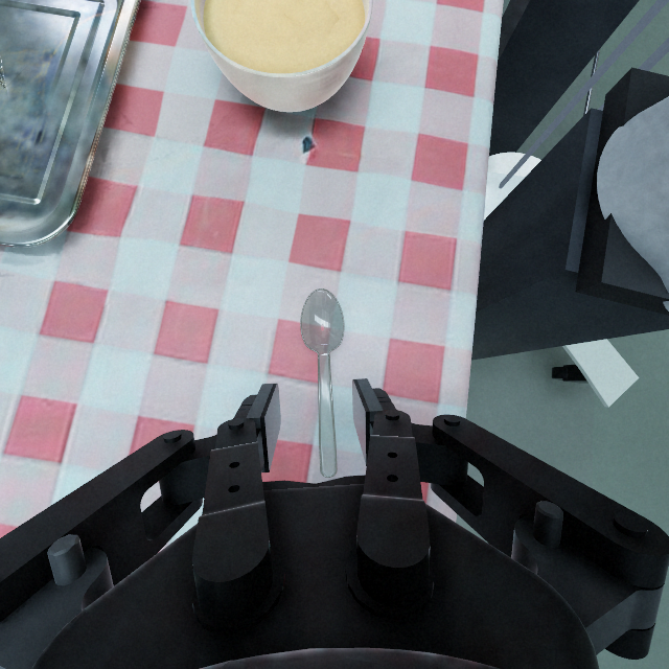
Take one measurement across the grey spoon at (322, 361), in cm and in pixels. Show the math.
True span ~ 12.6 cm
Edge pixels: (322, 288), (322, 475)
Span in pixels = 475 - 288 = 187 px
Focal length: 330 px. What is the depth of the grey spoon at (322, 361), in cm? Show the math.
Distance from the camera = focal length * true span / span in pixels = 330 * 12.6 / 187 = 22.2 cm
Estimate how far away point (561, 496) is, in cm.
7.3
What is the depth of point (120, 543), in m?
0.079
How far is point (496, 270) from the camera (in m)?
0.368
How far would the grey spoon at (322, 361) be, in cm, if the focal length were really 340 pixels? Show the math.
Distance from the camera = focal length * true span / span in pixels = 340 * 12.6 / 187 = 22.9 cm
